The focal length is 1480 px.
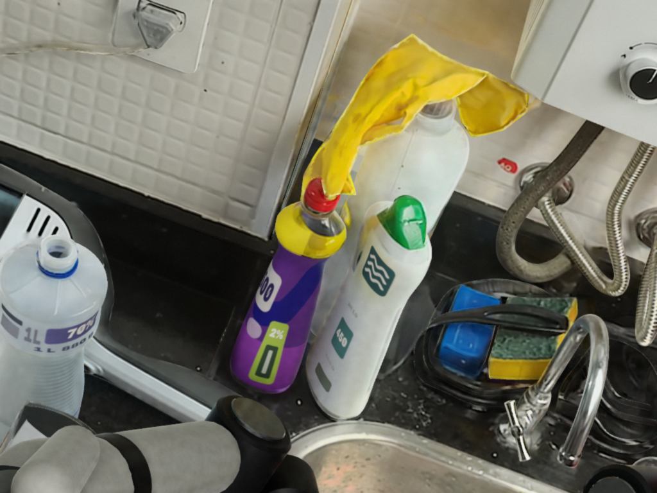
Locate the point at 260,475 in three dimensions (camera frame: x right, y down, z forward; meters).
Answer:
(-0.049, 0.165, 1.067)

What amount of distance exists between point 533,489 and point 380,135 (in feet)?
1.30

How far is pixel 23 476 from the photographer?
31.65 inches

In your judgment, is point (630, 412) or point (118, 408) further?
point (630, 412)

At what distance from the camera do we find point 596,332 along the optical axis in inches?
51.07

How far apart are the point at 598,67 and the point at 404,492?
49.5 cm

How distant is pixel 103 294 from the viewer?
1.16 meters

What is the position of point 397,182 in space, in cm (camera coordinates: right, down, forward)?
(6.2, -5.7, 133.1)

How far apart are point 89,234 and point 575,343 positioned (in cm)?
46.2

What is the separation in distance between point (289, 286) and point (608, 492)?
400 millimetres

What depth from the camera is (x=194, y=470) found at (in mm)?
988

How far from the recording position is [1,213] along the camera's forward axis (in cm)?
140.7

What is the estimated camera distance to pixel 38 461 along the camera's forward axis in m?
0.81

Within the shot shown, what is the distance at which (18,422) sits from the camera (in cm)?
113.9

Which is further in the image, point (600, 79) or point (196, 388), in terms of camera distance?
point (196, 388)

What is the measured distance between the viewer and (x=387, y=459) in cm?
145.7
